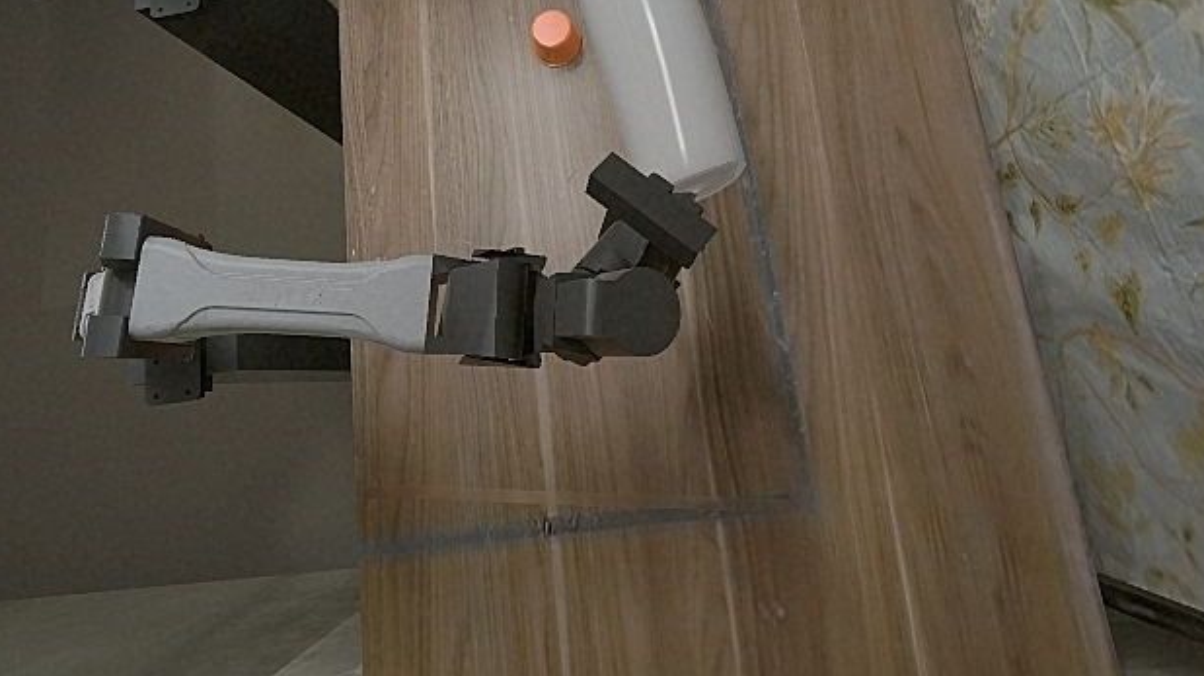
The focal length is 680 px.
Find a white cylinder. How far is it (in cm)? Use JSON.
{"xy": [692, 125], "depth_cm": 58.2}
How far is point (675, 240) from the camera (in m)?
0.45
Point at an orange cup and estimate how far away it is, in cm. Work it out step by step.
Position in the image: (550, 49)
Opposite edges: (557, 10), (557, 68)
Span in pixels = 68 - 10 = 58 px
True span: about 6.6 cm
Distance = focal length * true span / span in pixels = 680 * 6.6 / 58 = 77.4 cm
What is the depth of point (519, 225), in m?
0.79
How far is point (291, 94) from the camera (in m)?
1.21
